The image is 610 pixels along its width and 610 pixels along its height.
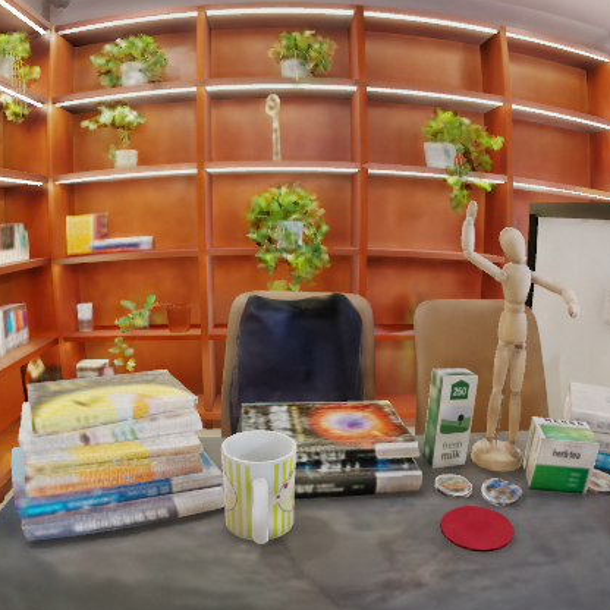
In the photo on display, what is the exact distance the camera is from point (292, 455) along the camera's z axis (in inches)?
18.64

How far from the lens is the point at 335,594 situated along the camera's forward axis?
389 mm

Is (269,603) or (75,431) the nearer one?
(269,603)

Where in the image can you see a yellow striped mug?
(251,478)

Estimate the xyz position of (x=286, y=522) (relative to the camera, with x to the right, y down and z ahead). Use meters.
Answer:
(-0.017, 0.228, 0.481)

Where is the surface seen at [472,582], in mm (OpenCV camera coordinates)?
(168, 258, 400)

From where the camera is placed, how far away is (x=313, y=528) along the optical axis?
494 mm

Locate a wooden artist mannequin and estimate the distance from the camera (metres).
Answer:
(521,282), 0.597 metres

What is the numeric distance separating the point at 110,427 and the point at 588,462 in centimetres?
60.2

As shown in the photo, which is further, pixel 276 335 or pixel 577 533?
pixel 276 335

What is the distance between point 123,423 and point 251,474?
187mm

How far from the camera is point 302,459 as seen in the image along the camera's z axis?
1.913 ft

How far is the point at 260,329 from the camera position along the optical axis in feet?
3.987

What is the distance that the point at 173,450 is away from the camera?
52.8 centimetres

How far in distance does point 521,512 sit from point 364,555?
0.214 m

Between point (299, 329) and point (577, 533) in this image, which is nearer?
point (577, 533)

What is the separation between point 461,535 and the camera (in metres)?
0.472

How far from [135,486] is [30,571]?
15.3 centimetres

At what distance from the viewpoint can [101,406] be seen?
21.33 inches
